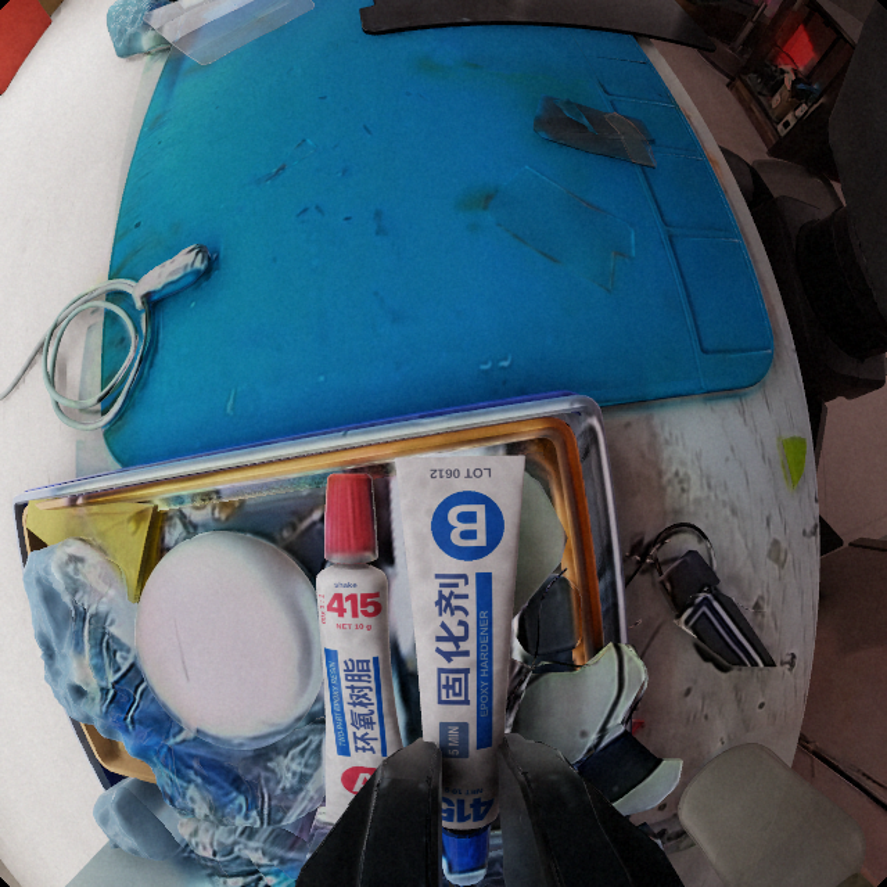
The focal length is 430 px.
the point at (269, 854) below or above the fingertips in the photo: below
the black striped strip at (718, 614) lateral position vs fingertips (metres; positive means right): 0.070
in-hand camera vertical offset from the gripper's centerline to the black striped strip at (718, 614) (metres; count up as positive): 0.013
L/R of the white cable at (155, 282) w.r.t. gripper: left
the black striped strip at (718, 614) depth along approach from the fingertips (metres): 0.024
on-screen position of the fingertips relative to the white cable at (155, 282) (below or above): below
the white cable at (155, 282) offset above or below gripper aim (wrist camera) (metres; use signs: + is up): 0.103
